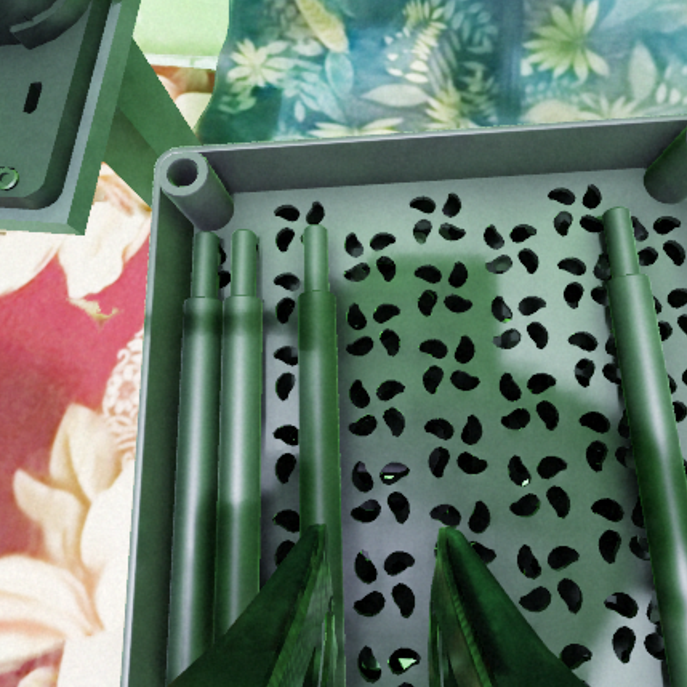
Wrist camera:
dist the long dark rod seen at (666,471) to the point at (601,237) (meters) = 0.07
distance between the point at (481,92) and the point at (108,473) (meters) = 0.68
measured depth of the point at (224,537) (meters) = 0.13
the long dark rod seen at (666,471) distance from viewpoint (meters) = 0.13
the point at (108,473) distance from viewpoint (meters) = 0.69
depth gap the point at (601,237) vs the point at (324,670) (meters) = 0.07
